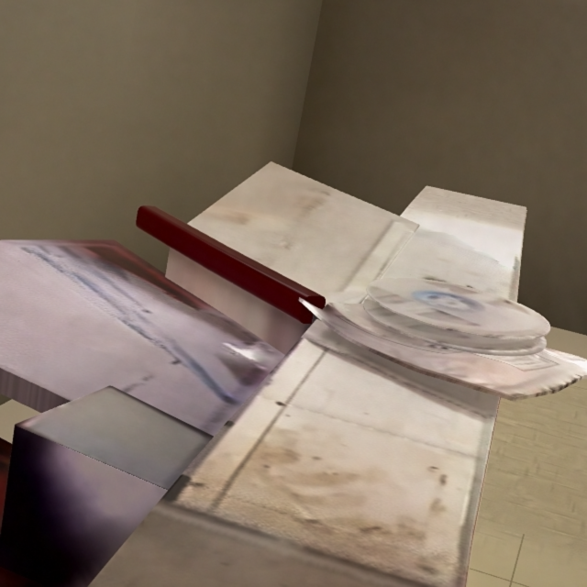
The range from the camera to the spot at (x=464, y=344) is 92.0 cm.
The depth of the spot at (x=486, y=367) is 86.1 cm.
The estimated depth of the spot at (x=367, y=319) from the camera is 98.2 cm.
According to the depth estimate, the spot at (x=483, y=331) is 91.4 cm from the camera.
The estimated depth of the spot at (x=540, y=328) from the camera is 95.6 cm.
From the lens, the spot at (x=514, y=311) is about 99.9 cm away.
